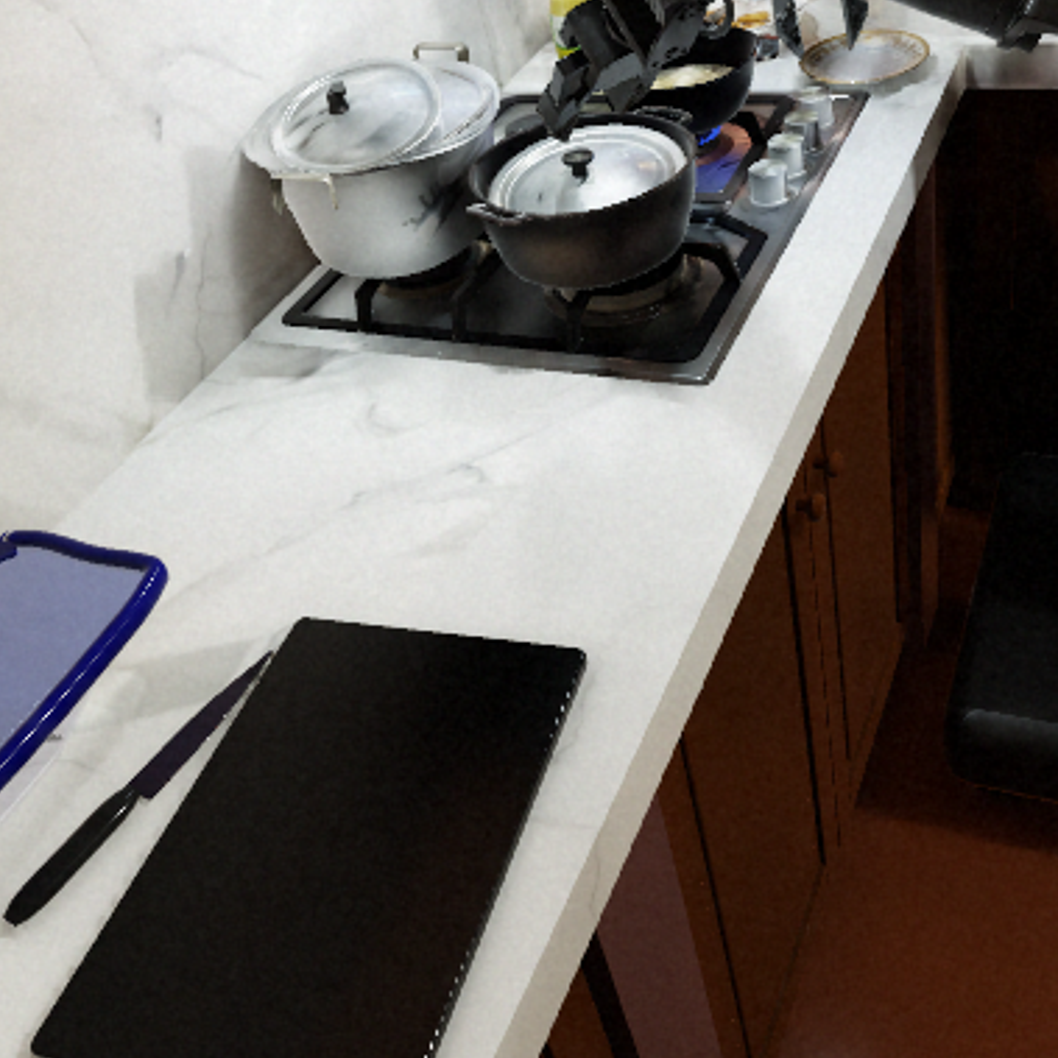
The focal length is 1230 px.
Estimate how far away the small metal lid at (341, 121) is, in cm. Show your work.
Actual size ≈ 16.2 cm
Endpoints: (273, 144), (438, 89)
Apparent size = √((438 - 273)² + (144 - 89)²) = 174 px
Depth = focal length × actual size / apparent size = 1230 × 16.2 / 174 = 114.5 cm
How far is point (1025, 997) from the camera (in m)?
1.50
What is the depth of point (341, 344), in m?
1.21
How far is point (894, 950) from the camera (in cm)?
157.3
